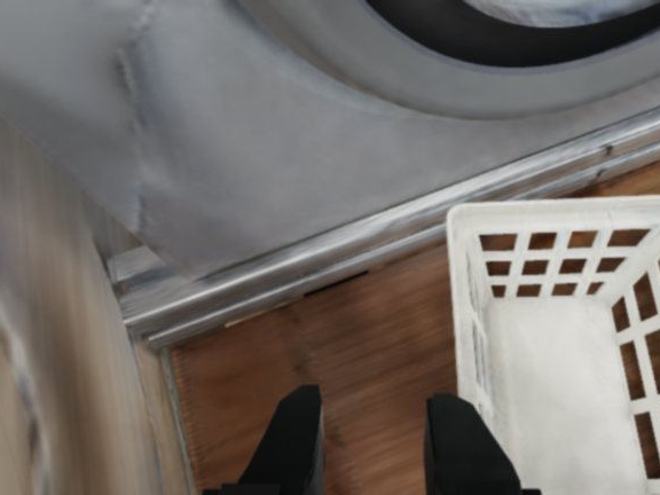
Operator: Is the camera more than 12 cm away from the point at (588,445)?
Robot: Yep
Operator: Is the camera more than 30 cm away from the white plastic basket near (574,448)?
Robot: Nope
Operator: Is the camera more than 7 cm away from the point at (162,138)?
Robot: Yep
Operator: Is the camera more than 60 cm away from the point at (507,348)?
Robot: Nope
